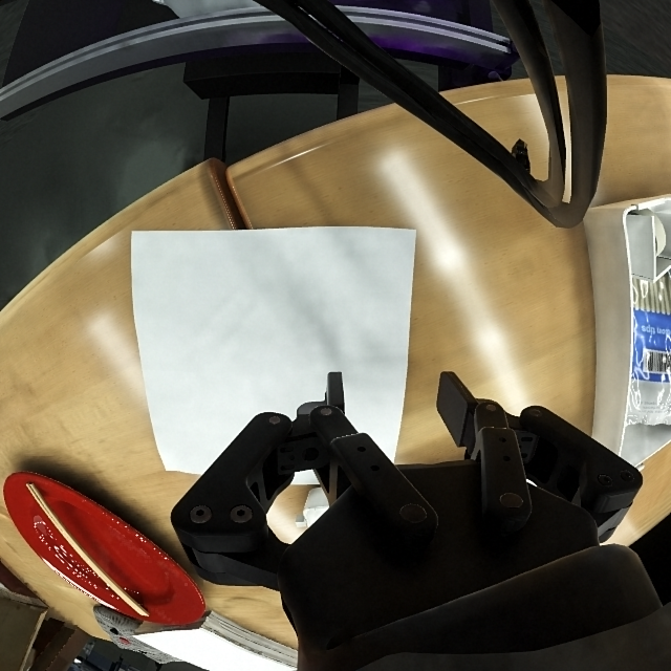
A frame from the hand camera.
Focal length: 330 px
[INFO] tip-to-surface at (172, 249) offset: 0.117 meters left / 0.071 meters up / 0.021 meters forward
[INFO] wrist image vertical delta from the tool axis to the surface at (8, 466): 0.127 meters down
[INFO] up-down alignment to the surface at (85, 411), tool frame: 0.038 meters down
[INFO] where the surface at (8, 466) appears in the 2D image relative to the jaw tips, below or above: below
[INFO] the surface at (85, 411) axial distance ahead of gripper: 0.023 meters
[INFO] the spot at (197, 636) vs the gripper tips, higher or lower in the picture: lower
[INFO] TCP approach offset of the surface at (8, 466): 0.023 meters
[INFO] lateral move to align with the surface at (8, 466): 0.385 meters left
